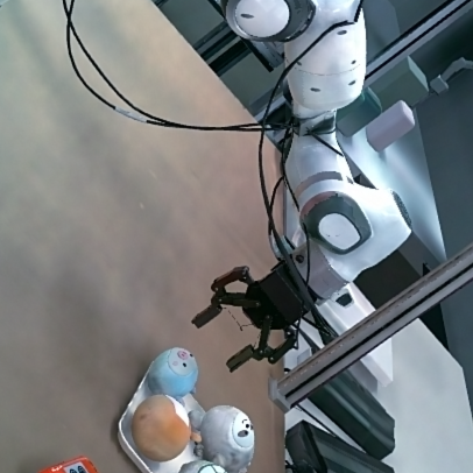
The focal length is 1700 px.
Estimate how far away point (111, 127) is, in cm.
319.8
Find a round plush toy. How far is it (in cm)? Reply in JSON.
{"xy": [152, 437], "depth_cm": 239.8}
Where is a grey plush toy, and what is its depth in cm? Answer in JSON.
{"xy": [238, 450], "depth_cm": 259.1}
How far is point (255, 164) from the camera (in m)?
3.879
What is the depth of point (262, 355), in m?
2.578
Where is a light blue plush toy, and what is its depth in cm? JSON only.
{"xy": [175, 381], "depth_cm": 256.7}
